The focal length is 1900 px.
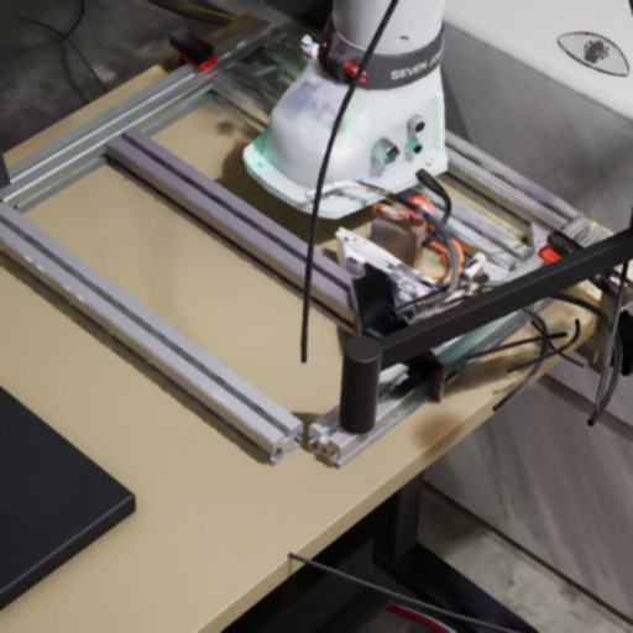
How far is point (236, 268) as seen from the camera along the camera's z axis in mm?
1948

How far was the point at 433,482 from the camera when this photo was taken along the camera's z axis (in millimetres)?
2727

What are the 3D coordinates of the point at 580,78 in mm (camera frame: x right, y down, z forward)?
(293, -265, 2108)

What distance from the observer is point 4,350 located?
72.99 inches

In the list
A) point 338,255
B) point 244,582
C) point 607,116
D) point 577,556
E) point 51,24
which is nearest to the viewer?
point 244,582

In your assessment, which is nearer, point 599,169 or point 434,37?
point 434,37

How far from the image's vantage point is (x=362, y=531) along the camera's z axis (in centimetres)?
202.6

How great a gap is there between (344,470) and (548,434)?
30.44 inches

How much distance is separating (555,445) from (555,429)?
29 millimetres

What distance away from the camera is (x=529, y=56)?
2141 millimetres

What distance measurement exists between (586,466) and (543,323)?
62.9cm

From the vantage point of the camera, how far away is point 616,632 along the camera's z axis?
2.58 meters

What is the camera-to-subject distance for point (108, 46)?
348.3 cm

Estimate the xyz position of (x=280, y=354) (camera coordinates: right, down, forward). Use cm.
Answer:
(-3.6, 3.7, 186.4)

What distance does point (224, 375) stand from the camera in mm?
1797

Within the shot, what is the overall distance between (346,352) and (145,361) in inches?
9.72

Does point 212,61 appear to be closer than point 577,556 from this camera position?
Yes

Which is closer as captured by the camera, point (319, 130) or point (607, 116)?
point (319, 130)

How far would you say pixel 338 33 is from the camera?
190.1 centimetres

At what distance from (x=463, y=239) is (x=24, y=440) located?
0.51 meters

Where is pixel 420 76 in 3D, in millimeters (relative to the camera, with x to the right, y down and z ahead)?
(105, -242, 1910)

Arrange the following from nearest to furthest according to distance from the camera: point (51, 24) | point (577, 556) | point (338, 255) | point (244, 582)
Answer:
point (244, 582), point (338, 255), point (577, 556), point (51, 24)

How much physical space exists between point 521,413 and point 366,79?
74.1cm
